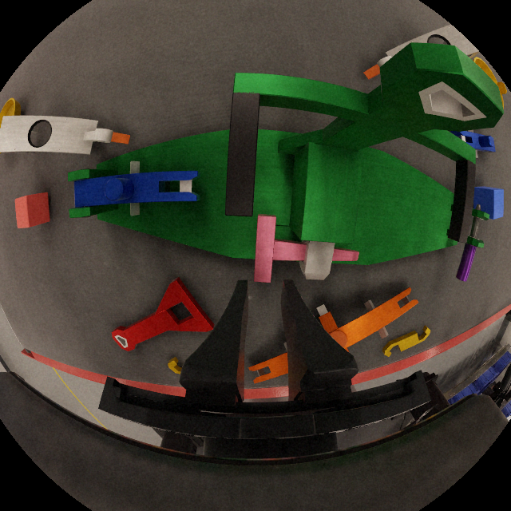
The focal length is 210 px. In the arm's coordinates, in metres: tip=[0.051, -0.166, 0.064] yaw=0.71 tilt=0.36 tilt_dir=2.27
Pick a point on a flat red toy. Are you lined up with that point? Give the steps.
Flat red toy: at (176, 288)
Going straight down, the gripper lands at: (262, 265)
Gap right in the picture ~ -0.077 m
Gap up in the picture ~ -0.018 m
Picture right, in the arm's axes = (cos(yaw), sin(yaw)) = (cos(0.71), sin(0.71)) = (0.758, 0.652)
Picture up, in the arm's axes = (-sin(yaw), cos(yaw)) = (-0.652, 0.758)
Move = gap right * picture right + gap up * picture up = -0.077 * (0.758, 0.652) + (-0.018) * (-0.652, 0.758) = (-0.047, -0.064) m
New position = tip + move = (0.051, -0.166) + (-0.047, -0.064) = (0.004, -0.230) m
Distance to move = sqrt((-0.047)**2 + (-0.064)**2) = 0.079 m
Lined up (within 0.02 m)? 0.079 >= 0.02, so no
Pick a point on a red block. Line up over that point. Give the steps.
Red block: at (25, 205)
Going straight down, the gripper lands at: (262, 265)
Gap right in the picture ~ -0.252 m
Gap up in the picture ~ 0.080 m
Picture right, in the arm's axes = (cos(yaw), sin(yaw)) = (cos(0.71), sin(0.71)) = (0.758, 0.652)
Picture up, in the arm's axes = (-sin(yaw), cos(yaw)) = (-0.652, 0.758)
Move = gap right * picture right + gap up * picture up = -0.252 * (0.758, 0.652) + 0.080 * (-0.652, 0.758) = (-0.243, -0.104) m
New position = tip + move = (0.051, -0.166) + (-0.243, -0.104) = (-0.192, -0.270) m
Distance to move = sqrt((-0.243)**2 + (-0.104)**2) = 0.264 m
Lined up before moving (within 0.02 m)? 0.264 >= 0.02, so no
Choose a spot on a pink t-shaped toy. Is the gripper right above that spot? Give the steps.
Pink t-shaped toy: at (269, 244)
Going straight down, the gripper lands at: (262, 265)
Gap right in the picture ~ 0.003 m
Gap up in the picture ~ 0.029 m
Picture right, in the arm's axes = (cos(yaw), sin(yaw)) = (cos(0.71), sin(0.71)) = (0.758, 0.652)
Picture up, in the arm's axes = (-sin(yaw), cos(yaw)) = (-0.652, 0.758)
Move = gap right * picture right + gap up * picture up = 0.003 * (0.758, 0.652) + 0.029 * (-0.652, 0.758) = (-0.017, 0.024) m
New position = tip + move = (0.051, -0.166) + (-0.017, 0.024) = (0.034, -0.142) m
Distance to move = sqrt((-0.017)**2 + 0.024**2) = 0.029 m
Lined up (within 0.02 m)? 0.029 >= 0.02, so no
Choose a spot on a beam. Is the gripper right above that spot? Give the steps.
Beam: at (386, 309)
Going straight down, the gripper lands at: (262, 265)
Gap right in the picture ~ 0.118 m
Gap up in the picture ~ -0.035 m
Picture right, in the arm's axes = (cos(yaw), sin(yaw)) = (cos(0.71), sin(0.71)) = (0.758, 0.652)
Picture up, in the arm's axes = (-sin(yaw), cos(yaw)) = (-0.652, 0.758)
Move = gap right * picture right + gap up * picture up = 0.118 * (0.758, 0.652) + (-0.035) * (-0.652, 0.758) = (0.112, 0.050) m
New position = tip + move = (0.051, -0.166) + (0.112, 0.050) = (0.163, -0.116) m
Distance to move = sqrt(0.112**2 + 0.050**2) = 0.123 m
Lined up (within 0.02 m)? 0.123 >= 0.02, so no
